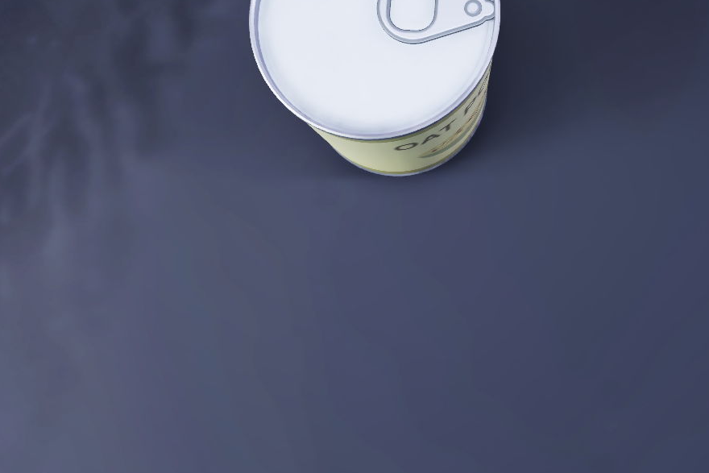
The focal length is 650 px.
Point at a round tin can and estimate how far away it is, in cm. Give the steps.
Pixel: (383, 78)
Edge pixels: (249, 9), (493, 54)
Size in the image = √((493 − 249)² + (54 − 9)²) = 248 px
Real size ≈ 7.4 cm
Distance from the camera = focal length × real size ÷ size in the image = 650 × 7.4 ÷ 248 = 19.4 cm
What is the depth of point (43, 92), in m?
0.29
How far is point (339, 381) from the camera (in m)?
0.26
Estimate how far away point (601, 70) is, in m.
0.27
